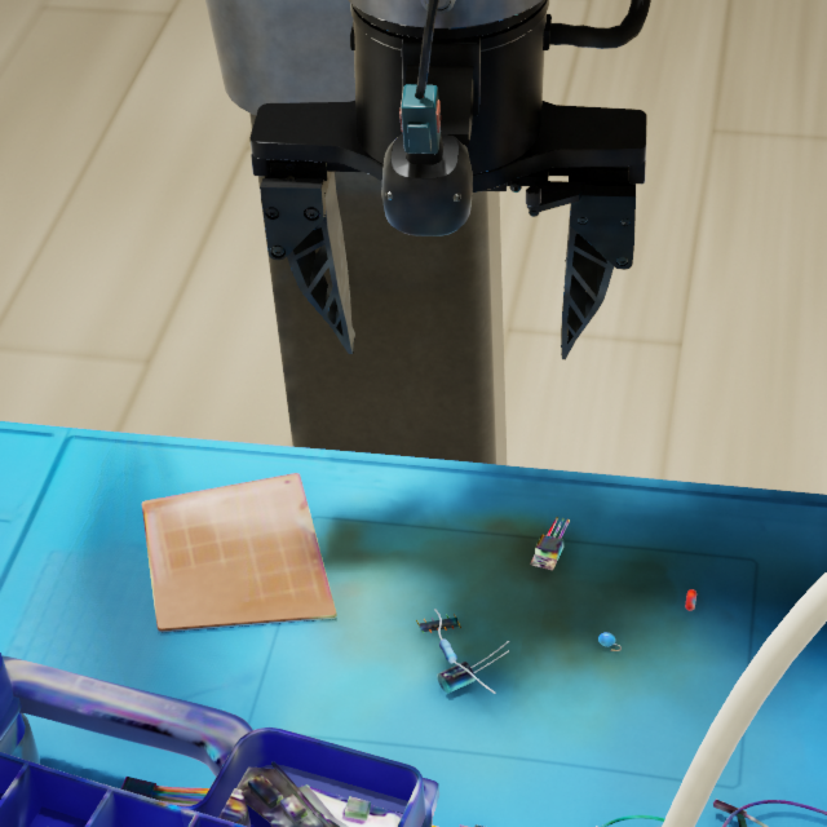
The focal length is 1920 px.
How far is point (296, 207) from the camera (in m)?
0.699
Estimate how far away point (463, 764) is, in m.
0.734
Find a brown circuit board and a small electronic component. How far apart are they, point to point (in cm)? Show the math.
Brown circuit board: pixel (261, 548), depth ≈ 82.2 cm
Small electronic component: pixel (552, 548), depth ≈ 80.8 cm
Offset in the image plane ≈ 12.3 cm
Depth offset = 82.2 − 80.8 = 1.4 cm
Total distance = √(offset in the image plane² + depth offset²) = √(12.3² + 1.4²) = 12.4 cm
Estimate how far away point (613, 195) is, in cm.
68.2
